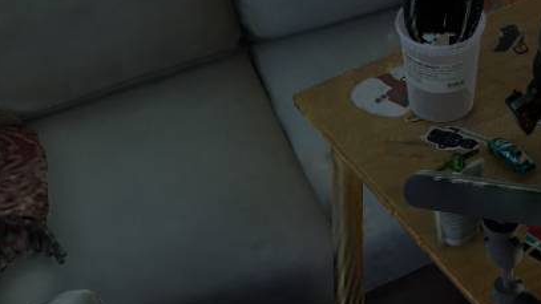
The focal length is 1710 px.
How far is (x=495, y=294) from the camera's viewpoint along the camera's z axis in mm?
1545

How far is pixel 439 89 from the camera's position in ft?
7.227

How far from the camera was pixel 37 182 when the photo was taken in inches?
117.25

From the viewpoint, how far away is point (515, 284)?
5.050ft

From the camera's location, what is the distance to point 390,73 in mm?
2339

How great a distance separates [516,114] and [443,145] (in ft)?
0.739

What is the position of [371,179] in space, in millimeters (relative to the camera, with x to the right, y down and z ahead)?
(129, 36, 2183)

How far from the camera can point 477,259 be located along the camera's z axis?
206.1cm

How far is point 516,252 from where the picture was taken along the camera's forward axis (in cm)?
150.2

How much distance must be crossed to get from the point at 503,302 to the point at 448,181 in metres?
0.131

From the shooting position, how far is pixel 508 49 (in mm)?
2354

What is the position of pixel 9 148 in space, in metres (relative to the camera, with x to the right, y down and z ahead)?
(-0.461, -0.007, 3.046)

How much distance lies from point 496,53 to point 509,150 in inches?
8.95

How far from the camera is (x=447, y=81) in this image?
2.193 metres

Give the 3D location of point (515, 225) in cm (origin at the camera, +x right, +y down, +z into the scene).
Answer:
(21.4, 6.4, 149.3)
